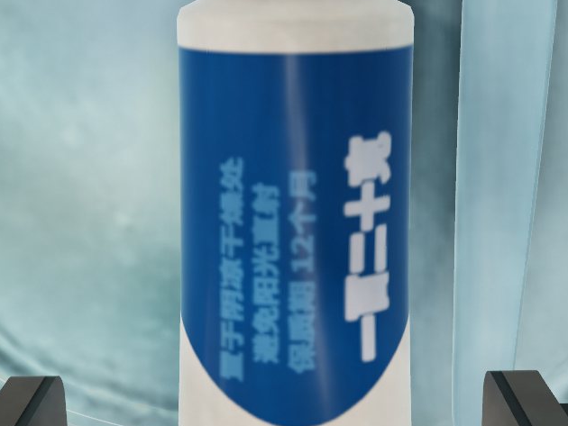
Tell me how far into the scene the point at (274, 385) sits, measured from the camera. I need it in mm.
166 millimetres.
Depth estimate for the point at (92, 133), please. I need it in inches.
8 inches.
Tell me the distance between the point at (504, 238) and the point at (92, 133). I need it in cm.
8 centimetres.
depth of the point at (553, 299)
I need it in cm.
23 centimetres.
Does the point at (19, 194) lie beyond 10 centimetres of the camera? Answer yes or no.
Yes.
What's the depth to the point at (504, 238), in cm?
18 centimetres.
